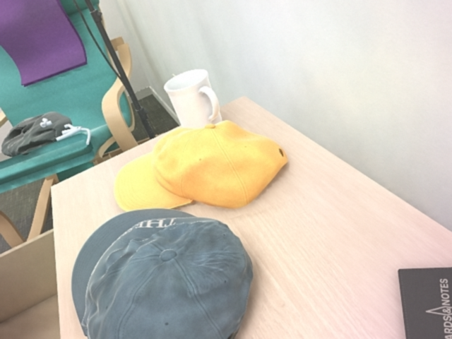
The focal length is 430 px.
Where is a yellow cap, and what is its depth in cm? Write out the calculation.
Position in the image: (229, 181)
Edges: (199, 128), (201, 202)
Size in the image = sqrt((201 - 199)**2 + (202 - 128)**2) = 74 px
True size ~ 9.9 cm
Depth = focal length * true size / size in the image = 430 * 9.9 / 74 = 57.5 cm
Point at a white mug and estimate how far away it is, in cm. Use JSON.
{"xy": [198, 89], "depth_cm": 69.5}
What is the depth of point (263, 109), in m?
0.77
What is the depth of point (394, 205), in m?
0.48
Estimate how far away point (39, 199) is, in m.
2.15
